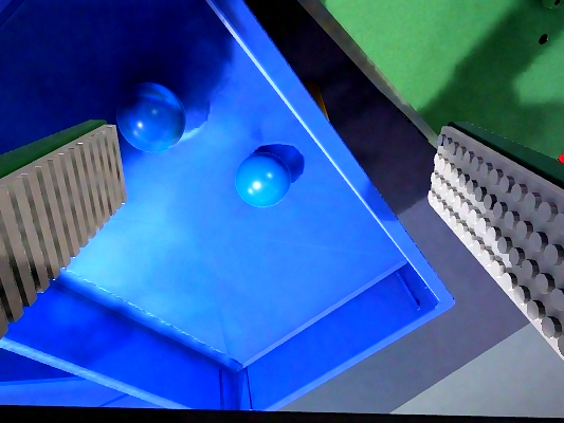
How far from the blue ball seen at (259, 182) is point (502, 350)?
1767 mm
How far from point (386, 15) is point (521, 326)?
1632 mm
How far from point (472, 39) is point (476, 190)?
490 mm
